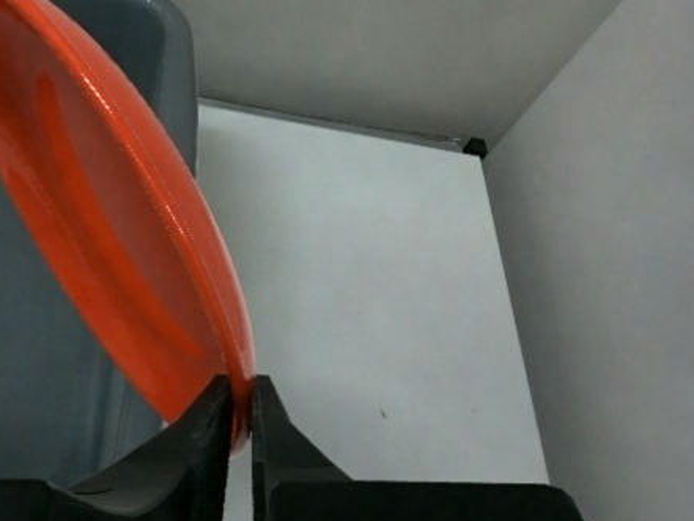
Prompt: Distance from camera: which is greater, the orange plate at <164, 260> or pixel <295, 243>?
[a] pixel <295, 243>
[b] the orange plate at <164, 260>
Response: [a] pixel <295, 243>

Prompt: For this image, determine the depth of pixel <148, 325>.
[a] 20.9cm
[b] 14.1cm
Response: [a] 20.9cm

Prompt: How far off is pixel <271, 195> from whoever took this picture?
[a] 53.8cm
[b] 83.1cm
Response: [a] 53.8cm

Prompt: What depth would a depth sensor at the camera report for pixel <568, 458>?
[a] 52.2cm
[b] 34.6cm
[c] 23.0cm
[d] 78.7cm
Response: [a] 52.2cm

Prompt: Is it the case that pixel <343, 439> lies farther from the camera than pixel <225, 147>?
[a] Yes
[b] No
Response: [b] No

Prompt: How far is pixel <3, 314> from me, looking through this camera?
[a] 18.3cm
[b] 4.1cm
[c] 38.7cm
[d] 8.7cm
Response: [c] 38.7cm

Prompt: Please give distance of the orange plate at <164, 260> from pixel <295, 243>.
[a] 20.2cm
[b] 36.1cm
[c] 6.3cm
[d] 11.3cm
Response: [b] 36.1cm

